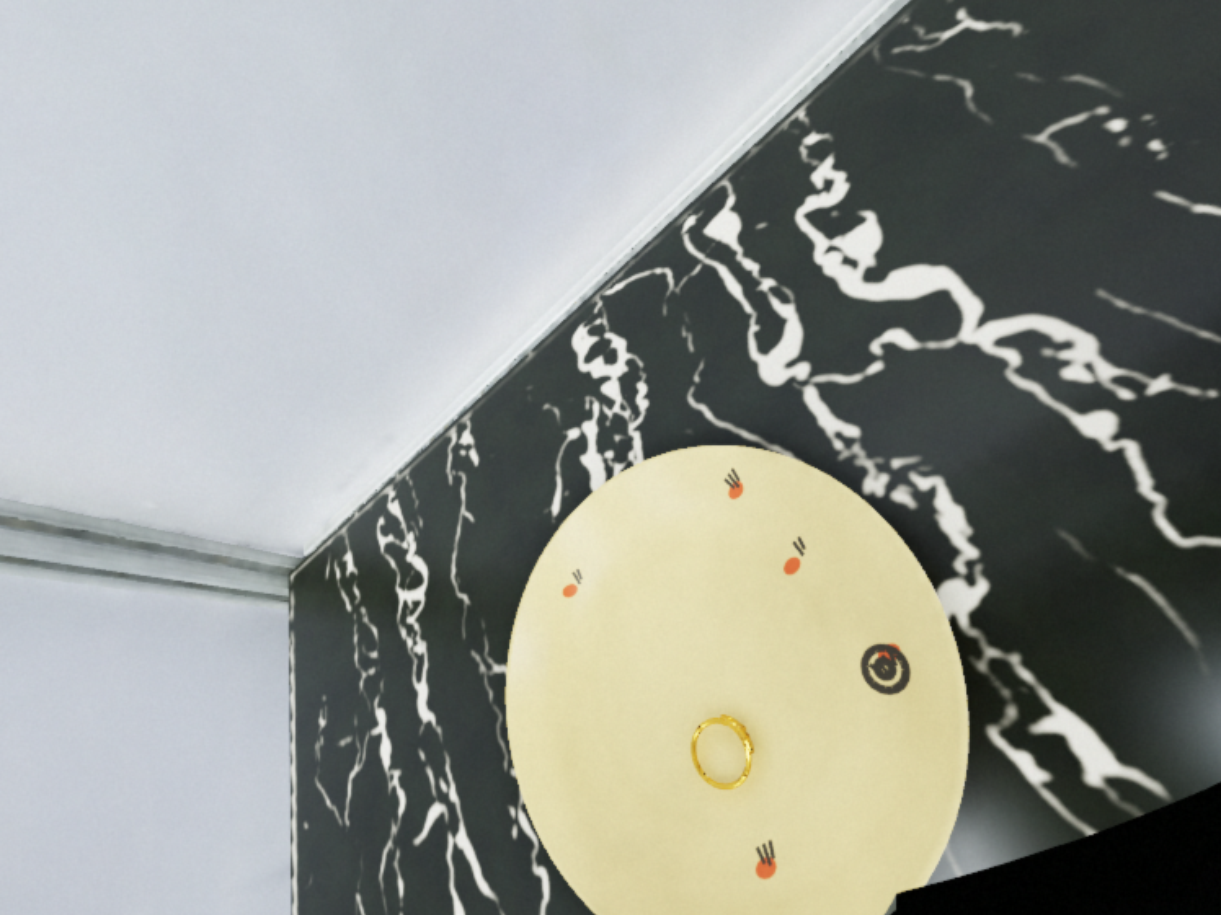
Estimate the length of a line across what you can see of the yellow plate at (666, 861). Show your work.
True span ≈ 14.6 cm
Opposite edges: (566, 880), (904, 543)
Span in pixels = √((904 − 566)² + (880 − 543)²) = 477 px
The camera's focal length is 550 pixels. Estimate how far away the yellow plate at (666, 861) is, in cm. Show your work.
Depth = focal length × true span ÷ span in pixels = 550 × 14.6 ÷ 477 = 16.8 cm
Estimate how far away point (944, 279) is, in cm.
17.7
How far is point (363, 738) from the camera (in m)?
0.286
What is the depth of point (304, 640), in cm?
35.0
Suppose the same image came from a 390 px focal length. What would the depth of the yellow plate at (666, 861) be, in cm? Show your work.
Depth = focal length × true span ÷ span in pixels = 390 × 14.6 ÷ 477 = 11.9 cm
